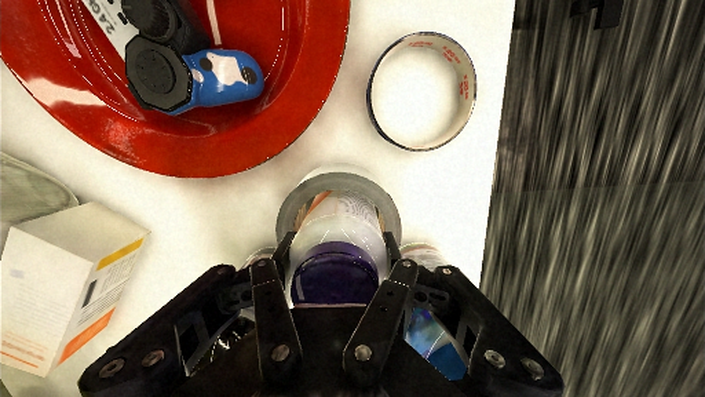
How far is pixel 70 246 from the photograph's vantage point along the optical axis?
0.573ft

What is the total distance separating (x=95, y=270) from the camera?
18.2 cm

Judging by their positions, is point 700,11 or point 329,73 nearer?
point 329,73

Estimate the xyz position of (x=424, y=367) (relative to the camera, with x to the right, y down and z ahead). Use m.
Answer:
(0.023, 0.053, 0.071)

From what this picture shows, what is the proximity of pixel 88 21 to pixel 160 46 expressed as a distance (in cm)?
9.3

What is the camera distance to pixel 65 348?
20.7cm

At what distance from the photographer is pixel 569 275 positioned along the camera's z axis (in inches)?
44.24

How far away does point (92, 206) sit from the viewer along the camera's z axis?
8.32 inches

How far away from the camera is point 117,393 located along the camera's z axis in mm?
63

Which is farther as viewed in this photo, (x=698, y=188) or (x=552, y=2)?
(x=698, y=188)

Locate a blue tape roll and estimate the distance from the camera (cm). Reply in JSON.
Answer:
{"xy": [450, 51], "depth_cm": 17.7}

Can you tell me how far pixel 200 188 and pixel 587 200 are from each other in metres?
1.439

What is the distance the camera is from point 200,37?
0.157 m

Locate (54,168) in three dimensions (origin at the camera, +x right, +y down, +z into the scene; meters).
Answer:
(-0.276, -0.027, 0.209)

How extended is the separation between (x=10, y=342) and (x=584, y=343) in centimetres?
202.7

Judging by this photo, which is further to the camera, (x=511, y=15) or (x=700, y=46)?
(x=700, y=46)

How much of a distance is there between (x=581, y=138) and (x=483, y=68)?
3.692 ft

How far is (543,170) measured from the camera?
968mm
